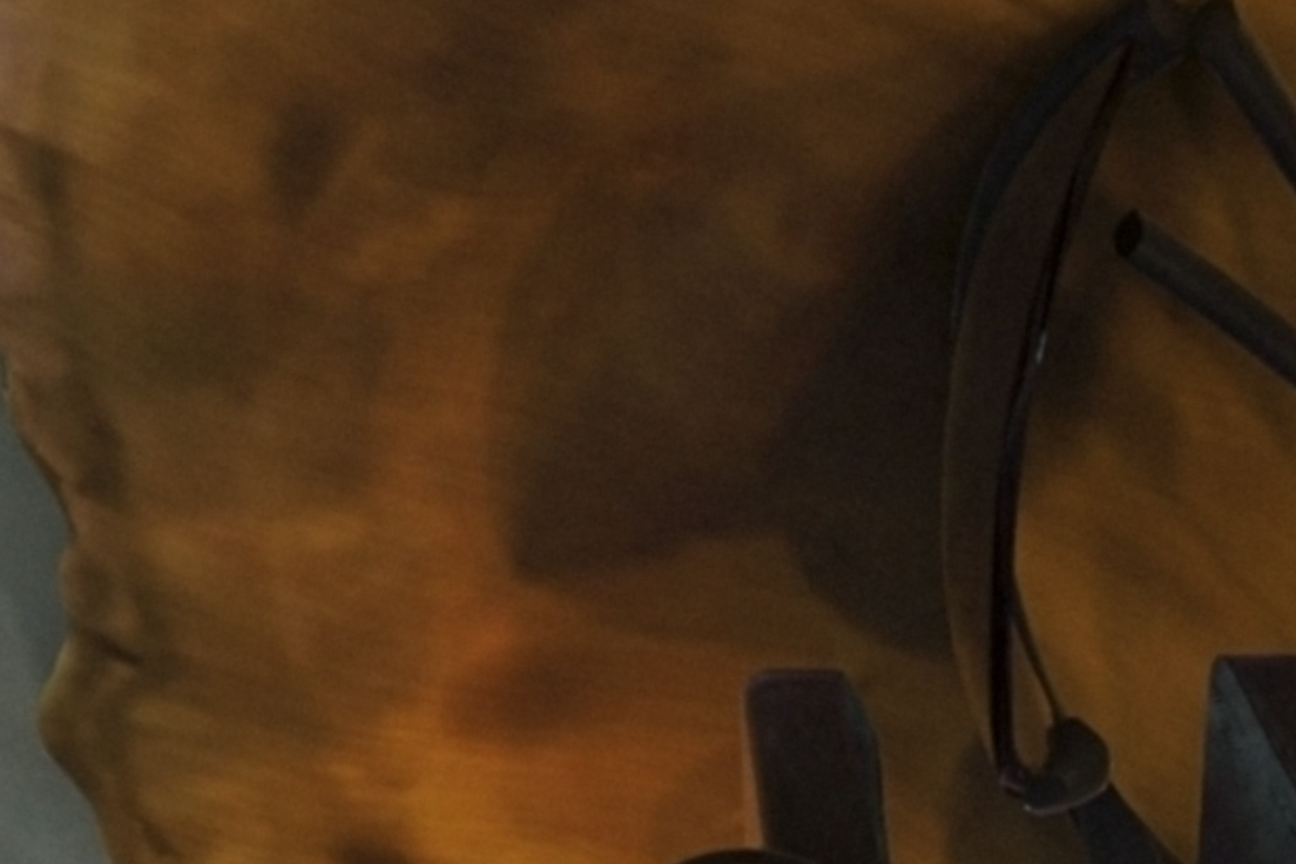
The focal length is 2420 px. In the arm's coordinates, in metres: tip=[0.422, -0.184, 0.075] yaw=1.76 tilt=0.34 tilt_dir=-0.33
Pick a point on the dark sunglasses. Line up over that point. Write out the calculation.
Dark sunglasses: pixel (1001, 684)
Where the gripper would land: (1038, 323)
Error right in the picture: about -0.001 m
Error up in the picture: about -0.011 m
Picture right, in the arm's axes = (cos(yaw), sin(yaw)) = (cos(1.76), sin(1.76)) = (-0.188, 0.982)
Picture up, in the arm's axes = (-sin(yaw), cos(yaw)) = (-0.982, -0.188)
Move = error right * picture right + error up * picture up = -0.001 * (-0.188, 0.982) + (-0.011) * (-0.982, -0.188) = (0.011, 0.001) m
Target = tip + move = (0.422, -0.184) + (0.011, 0.001) = (0.433, -0.183) m
Length of the move = sqrt(0.011^2 + 0.001^2) = 0.011 m
Lined up to begin with (within 0.02 m)? 0.011 < 0.02, so yes
